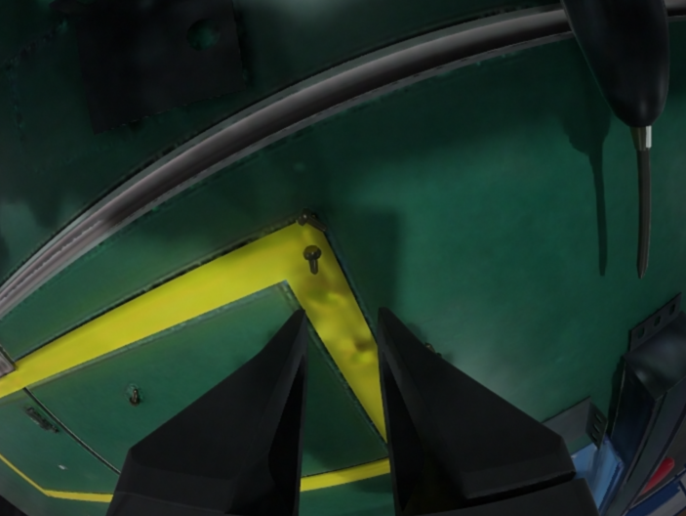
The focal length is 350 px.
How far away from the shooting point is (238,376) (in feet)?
0.217

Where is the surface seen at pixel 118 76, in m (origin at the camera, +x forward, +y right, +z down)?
(0.092, -0.078, -0.064)

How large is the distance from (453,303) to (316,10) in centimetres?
12.7

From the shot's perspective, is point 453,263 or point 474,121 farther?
point 453,263

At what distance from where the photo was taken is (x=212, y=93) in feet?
0.325

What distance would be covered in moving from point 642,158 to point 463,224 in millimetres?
77

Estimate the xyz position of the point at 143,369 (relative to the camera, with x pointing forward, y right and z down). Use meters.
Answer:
(0.161, -0.108, 0.061)

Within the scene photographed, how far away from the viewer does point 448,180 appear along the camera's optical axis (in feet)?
0.400

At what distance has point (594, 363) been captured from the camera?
177 millimetres

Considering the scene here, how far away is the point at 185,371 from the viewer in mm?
161

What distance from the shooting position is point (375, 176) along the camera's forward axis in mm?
120

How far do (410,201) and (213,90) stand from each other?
0.261 feet

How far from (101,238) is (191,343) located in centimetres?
6.5

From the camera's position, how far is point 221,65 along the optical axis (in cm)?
9.5

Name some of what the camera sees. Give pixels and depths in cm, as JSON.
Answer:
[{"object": "black bracket plate", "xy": [568, 419], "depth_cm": 20.1}]

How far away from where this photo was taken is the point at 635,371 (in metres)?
0.160

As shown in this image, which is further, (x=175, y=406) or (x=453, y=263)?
(x=175, y=406)

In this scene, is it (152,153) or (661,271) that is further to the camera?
(661,271)
